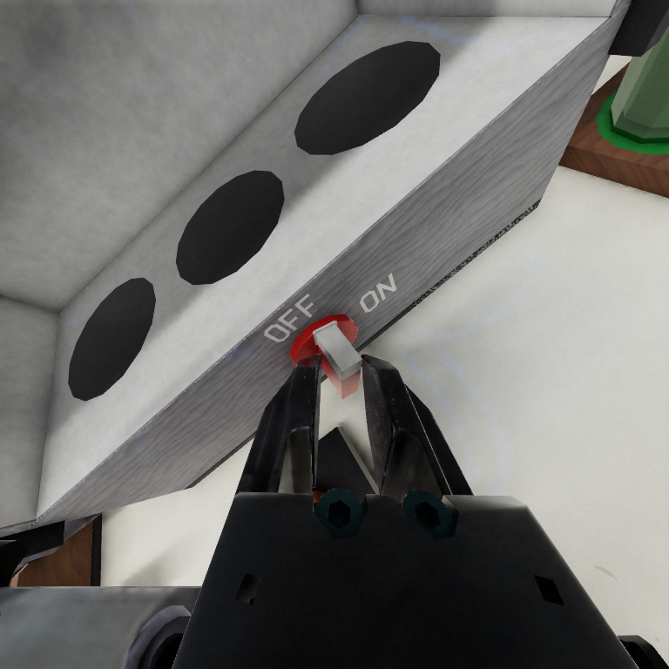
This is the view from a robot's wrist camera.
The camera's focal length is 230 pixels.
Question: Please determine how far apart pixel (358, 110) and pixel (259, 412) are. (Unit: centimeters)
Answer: 16.3 cm.

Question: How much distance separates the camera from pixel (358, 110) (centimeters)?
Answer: 10.5 cm.

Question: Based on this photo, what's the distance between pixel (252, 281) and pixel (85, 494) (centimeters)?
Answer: 12.0 cm.

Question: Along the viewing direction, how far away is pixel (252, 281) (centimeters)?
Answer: 9.4 cm.

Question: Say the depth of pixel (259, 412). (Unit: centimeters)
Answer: 13.5 cm.

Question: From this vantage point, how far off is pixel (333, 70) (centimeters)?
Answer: 12.7 cm.

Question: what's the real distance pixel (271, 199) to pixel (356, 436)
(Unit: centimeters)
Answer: 13.5 cm.

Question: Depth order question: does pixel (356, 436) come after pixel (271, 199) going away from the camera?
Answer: Yes.

